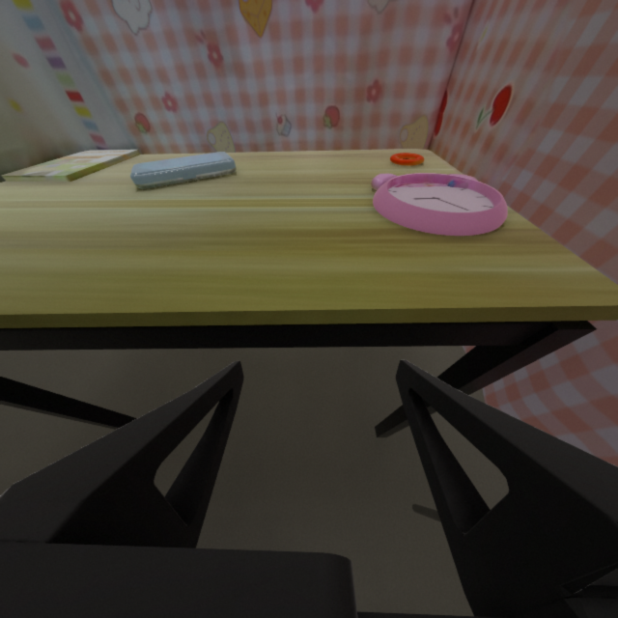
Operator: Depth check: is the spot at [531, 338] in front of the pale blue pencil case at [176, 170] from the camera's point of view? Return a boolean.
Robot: true
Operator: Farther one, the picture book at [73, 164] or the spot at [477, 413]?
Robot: the picture book at [73, 164]
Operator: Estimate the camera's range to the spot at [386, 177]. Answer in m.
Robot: approximately 0.343m
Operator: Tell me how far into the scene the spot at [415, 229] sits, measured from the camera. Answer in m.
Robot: approximately 0.262m
